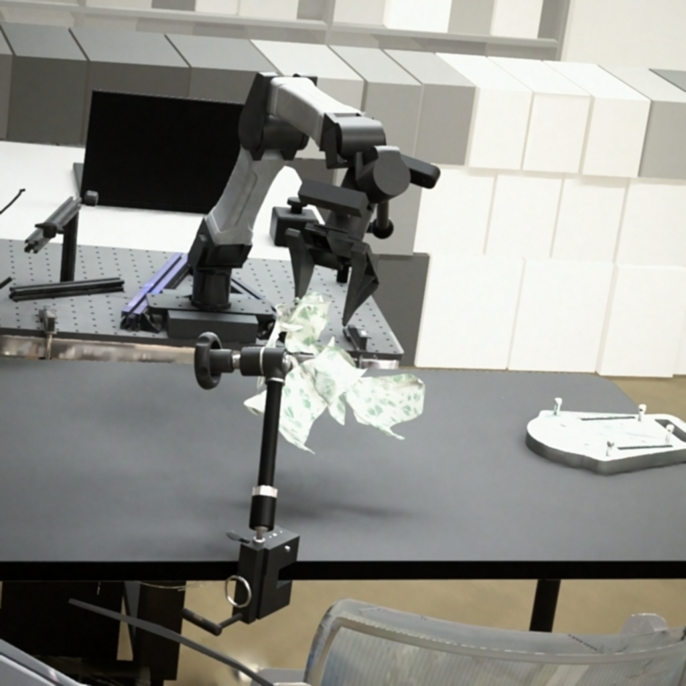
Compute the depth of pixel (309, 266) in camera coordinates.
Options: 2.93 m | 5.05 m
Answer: 2.93 m
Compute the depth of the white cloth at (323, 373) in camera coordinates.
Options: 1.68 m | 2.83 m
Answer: 2.83 m
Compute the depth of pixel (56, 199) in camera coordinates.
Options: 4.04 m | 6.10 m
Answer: 4.04 m
